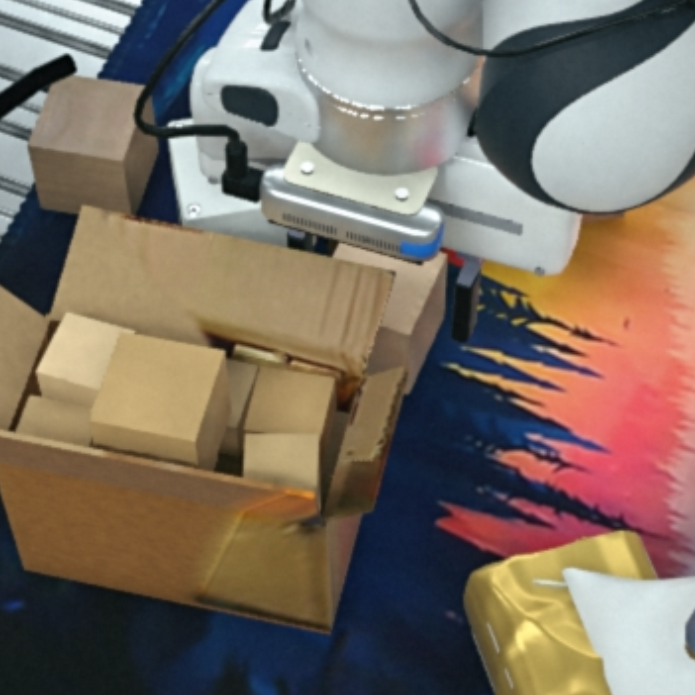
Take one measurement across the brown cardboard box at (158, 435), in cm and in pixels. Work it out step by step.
Real span ≈ 19.3 cm
Edges: (126, 591), (203, 229)
Apparent span = √((203 − 126)² + (591 − 229)²) = 370 px
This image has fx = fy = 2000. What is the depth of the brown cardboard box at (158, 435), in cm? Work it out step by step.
Distance = focal length × real span / apparent span = 2000 × 19.3 / 370 = 104.3 cm
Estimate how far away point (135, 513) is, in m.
0.980
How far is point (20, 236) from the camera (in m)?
1.194
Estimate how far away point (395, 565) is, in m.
1.054
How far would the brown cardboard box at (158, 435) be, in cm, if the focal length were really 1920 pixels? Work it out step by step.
Distance = focal length × real span / apparent span = 1920 × 19.3 / 370 = 100.2 cm
